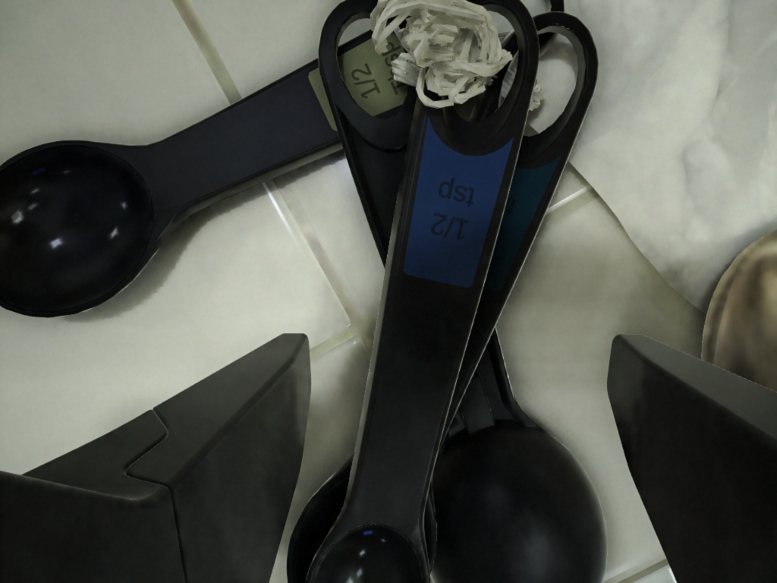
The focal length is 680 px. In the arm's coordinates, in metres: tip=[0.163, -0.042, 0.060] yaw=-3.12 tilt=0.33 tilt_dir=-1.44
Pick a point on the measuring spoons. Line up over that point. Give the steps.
Measuring spoons: pixel (530, 510)
Spot straight below the gripper: (454, 348)
Gap right in the image: about 0.015 m
Gap up in the image: about -0.033 m
Image right, in the arm's axes = (cos(yaw), sin(yaw)) = (cos(-3.12), sin(-3.12)) = (-1.000, -0.022)
Image up, in the arm's axes = (-sin(yaw), cos(yaw)) = (0.022, -1.000)
Move = gap right * image right + gap up * image up = 0.015 * (-1.000, -0.022) + (-0.033) * (0.022, -1.000) = (-0.016, 0.033) m
Goal = tip + move = (0.163, -0.042) + (-0.016, 0.033) = (0.147, -0.009) m
Distance to move = sqrt((-0.016)^2 + 0.033^2) = 0.037 m
Lined up before moving (within 0.02 m)? 0.037 >= 0.02, so no
